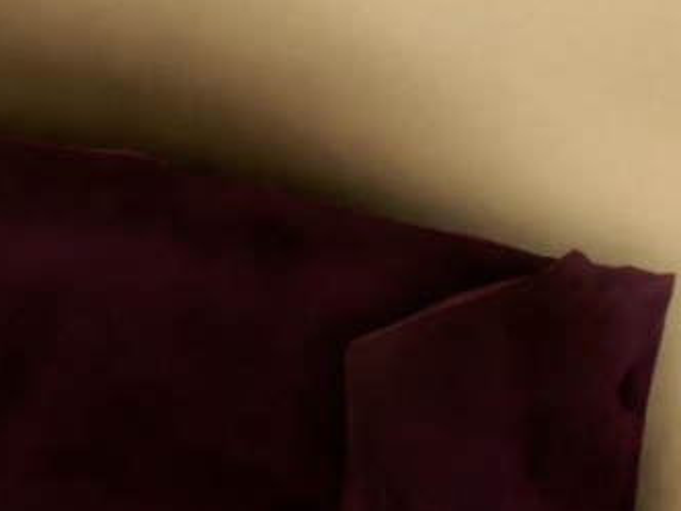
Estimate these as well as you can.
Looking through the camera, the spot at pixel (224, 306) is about 151 mm away.
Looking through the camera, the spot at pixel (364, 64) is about 155 mm away.
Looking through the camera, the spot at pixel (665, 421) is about 160 mm away.
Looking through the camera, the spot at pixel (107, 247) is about 150 mm away.
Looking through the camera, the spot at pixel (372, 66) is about 155 mm away.
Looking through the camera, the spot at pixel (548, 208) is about 157 mm away.
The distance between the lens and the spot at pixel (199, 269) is 150 mm.
